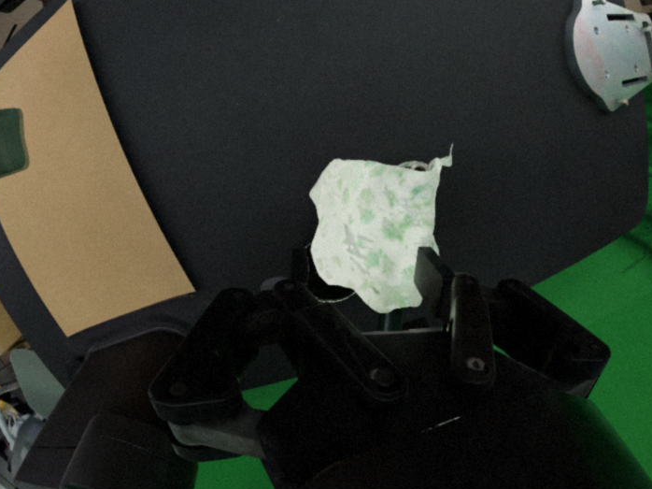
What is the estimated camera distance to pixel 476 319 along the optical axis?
92 millimetres

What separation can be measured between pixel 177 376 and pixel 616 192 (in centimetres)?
67.8

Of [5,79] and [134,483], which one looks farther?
[5,79]

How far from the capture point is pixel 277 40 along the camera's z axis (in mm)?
319

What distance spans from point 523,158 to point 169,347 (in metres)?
0.56

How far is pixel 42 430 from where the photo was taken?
0.28 meters

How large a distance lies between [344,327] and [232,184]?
330 millimetres

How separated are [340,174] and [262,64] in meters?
0.18

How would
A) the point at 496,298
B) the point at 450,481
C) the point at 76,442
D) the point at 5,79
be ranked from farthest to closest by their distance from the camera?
the point at 5,79
the point at 76,442
the point at 496,298
the point at 450,481

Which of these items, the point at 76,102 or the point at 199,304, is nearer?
the point at 76,102

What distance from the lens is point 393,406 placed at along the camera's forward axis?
0.215ft

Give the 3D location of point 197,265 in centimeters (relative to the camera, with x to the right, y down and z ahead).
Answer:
(-17.3, 2.8, 41.7)

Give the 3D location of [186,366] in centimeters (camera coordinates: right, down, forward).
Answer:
(-3.6, 3.2, 7.6)

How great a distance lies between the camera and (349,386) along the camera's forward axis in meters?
0.07

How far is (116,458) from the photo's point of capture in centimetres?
21.2

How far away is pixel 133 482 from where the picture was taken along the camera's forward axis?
7.87 inches

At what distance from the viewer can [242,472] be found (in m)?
0.46

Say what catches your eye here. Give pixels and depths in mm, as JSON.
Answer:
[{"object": "silver-grey plate", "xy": [611, 56], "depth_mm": 312}, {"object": "crumpled white cloth", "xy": [380, 266], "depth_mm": 232}, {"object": "tan rectangular sheet", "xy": [65, 231], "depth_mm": 378}]
